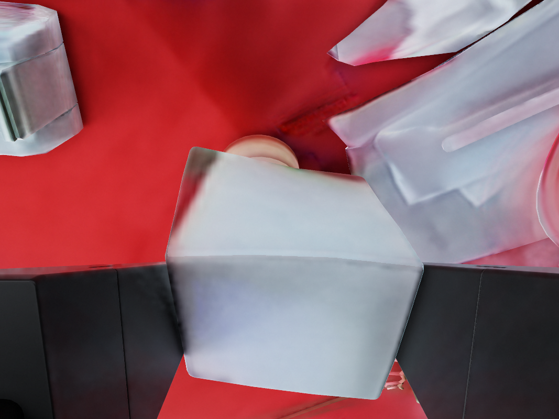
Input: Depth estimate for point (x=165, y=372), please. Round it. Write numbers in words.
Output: ten centimetres
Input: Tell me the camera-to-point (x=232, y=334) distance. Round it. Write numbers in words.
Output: ten centimetres
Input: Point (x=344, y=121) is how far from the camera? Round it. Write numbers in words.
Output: seventeen centimetres
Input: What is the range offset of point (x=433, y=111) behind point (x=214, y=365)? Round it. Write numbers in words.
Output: eight centimetres
